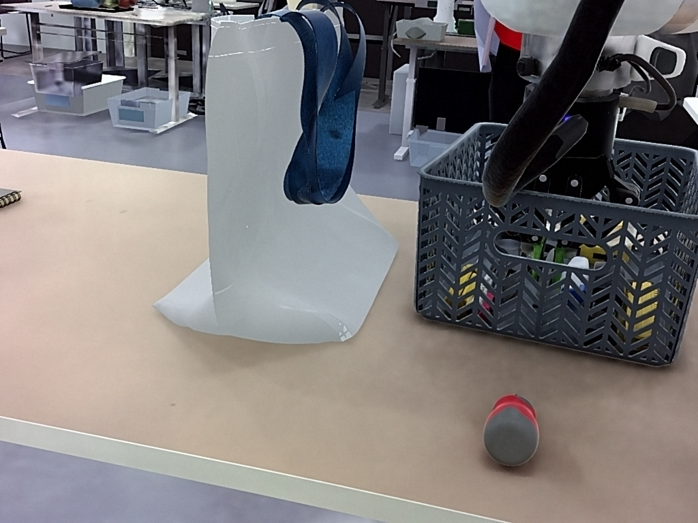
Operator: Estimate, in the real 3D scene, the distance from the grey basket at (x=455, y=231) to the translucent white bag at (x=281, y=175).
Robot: 16.9cm
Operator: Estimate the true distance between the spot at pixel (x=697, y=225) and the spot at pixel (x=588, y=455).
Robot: 19.0cm
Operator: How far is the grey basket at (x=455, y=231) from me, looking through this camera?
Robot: 63.1cm
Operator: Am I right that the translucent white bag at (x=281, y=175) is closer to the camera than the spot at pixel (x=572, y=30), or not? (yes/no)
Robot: no
